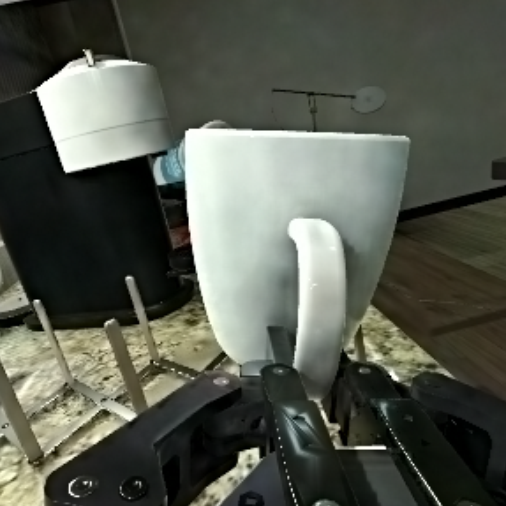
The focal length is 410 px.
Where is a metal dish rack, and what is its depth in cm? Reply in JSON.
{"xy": [27, 445], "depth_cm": 30.3}
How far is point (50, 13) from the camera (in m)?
1.61
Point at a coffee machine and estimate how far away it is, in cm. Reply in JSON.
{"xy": [25, 159], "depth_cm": 50.1}
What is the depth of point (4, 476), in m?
0.31
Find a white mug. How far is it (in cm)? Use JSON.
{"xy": [330, 194], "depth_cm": 14.4}
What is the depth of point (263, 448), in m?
0.12
